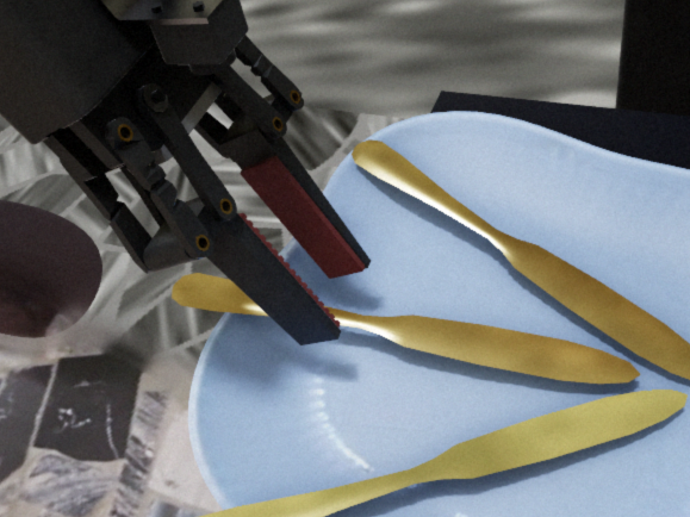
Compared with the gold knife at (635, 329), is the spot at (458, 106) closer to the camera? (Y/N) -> N.
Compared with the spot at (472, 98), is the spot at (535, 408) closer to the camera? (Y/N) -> Y.
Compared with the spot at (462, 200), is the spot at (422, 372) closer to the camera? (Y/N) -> Y.
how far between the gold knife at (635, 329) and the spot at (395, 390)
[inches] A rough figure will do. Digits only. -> 4
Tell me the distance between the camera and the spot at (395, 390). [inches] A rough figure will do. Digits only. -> 13
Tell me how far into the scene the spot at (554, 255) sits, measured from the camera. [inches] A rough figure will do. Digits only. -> 14
